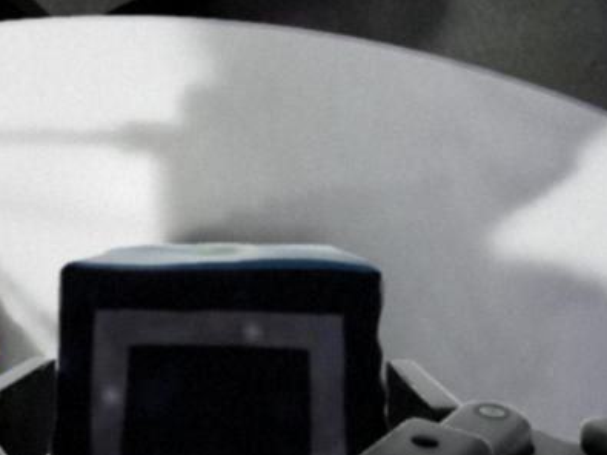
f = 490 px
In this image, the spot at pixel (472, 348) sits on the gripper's right.
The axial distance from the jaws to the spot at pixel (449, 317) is 4.7 cm.
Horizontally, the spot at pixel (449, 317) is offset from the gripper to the right.
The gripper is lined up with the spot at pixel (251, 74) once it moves 0.7 cm right and 10.4 cm up.
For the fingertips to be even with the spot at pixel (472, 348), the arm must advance 4.7 cm.
